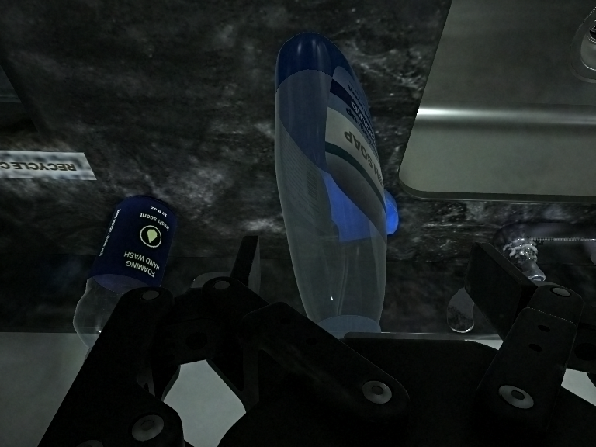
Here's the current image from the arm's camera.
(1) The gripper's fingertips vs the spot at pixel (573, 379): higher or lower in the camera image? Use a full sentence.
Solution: The gripper's fingertips are higher in the camera image.
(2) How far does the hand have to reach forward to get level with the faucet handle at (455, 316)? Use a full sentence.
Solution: Looking down the gripper's axis, the fingertips are behind the faucet handle at (455, 316) by 0.22 m.
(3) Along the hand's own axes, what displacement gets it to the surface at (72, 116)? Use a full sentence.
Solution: The hand-frame displacement from the fingertips to the surface at (72, 116) is 0.23 m left, 0.03 m up and 0.20 m forward.
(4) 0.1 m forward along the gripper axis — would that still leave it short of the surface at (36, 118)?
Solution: Yes.
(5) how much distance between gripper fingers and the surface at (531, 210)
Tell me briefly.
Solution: Distance from the fingertips to the surface at (531, 210): 0.36 m.
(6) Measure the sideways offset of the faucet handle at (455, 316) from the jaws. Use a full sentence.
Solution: The lateral shift required before the jaws line up with the faucet handle at (455, 316) is 0.15 m right.
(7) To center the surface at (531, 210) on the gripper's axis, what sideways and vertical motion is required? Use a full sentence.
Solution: In gripper coordinates, pointing the fingers straight at the surface at (531, 210) calls for a shift of 0.24 m right and 0.08 m down.
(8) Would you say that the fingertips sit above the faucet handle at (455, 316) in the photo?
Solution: Yes.
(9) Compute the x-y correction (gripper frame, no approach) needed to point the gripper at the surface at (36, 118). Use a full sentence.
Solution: Aligning the claw with the surface at (36, 118) in the gripper's frame takes 0.26 m left and 0.03 m up.
